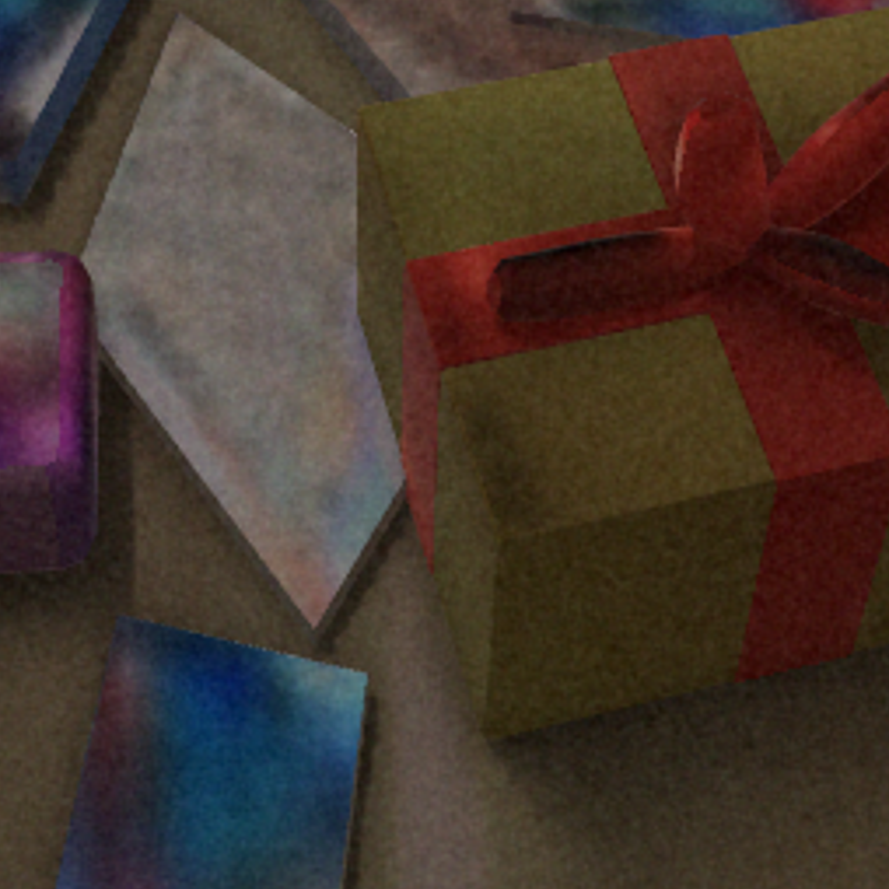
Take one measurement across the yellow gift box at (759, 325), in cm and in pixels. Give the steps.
Physical size ≈ 19.7 cm
Edge pixels: (693, 38), (837, 657)
Size in the image = √((837 - 693)² + (657 - 38)²) = 636 px
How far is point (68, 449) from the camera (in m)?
0.855
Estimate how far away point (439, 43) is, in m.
1.007
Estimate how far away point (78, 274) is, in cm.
89.9
